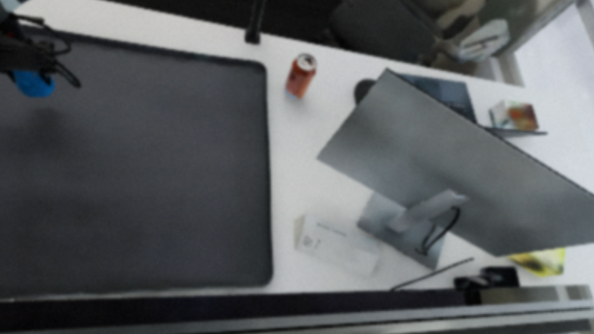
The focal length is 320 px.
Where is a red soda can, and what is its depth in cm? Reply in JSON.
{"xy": [297, 85], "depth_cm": 86.6}
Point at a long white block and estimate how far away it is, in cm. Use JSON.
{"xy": [345, 248], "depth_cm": 80.5}
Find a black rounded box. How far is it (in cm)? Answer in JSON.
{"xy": [467, 280], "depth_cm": 85.2}
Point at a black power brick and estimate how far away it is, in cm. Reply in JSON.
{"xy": [500, 276], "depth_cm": 89.8}
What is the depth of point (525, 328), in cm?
113.5
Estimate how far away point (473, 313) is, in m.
1.06
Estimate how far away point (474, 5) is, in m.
1.44
